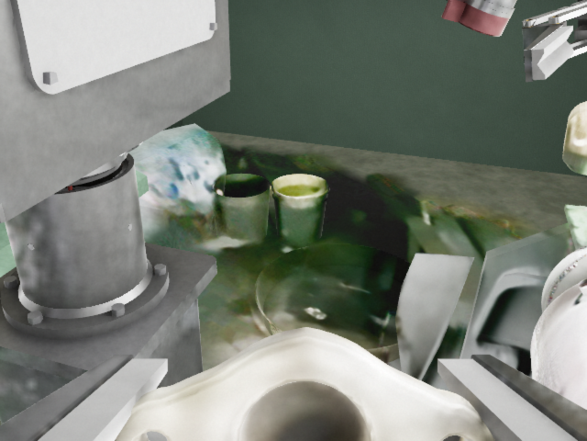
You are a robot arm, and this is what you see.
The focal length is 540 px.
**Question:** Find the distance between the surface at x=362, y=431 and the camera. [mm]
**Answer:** Close to 94 millimetres.

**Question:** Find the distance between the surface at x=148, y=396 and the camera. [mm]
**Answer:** Close to 92 millimetres.

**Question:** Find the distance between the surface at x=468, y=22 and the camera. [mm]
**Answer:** Close to 782 millimetres.

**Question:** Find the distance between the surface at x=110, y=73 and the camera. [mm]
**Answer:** Close to 314 millimetres.

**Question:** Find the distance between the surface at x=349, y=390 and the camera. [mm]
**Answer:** Close to 88 millimetres.

